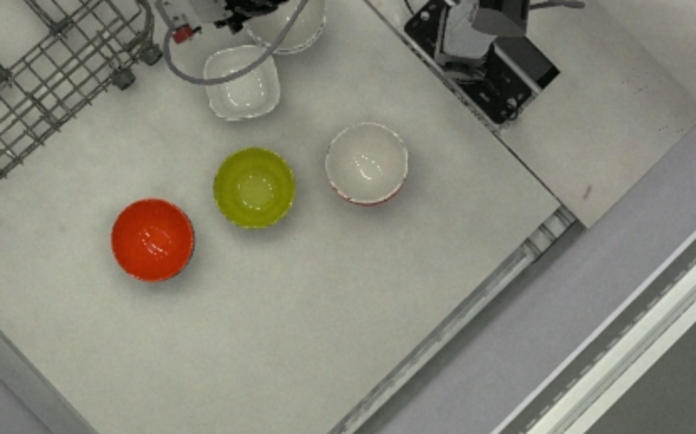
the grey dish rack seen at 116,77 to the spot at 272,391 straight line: 48 centimeters
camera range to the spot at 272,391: 181 centimeters
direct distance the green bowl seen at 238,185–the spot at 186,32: 37 centimeters
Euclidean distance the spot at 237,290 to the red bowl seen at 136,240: 16 centimeters
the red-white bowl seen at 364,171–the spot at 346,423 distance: 36 centimeters
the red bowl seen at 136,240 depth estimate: 181 centimeters
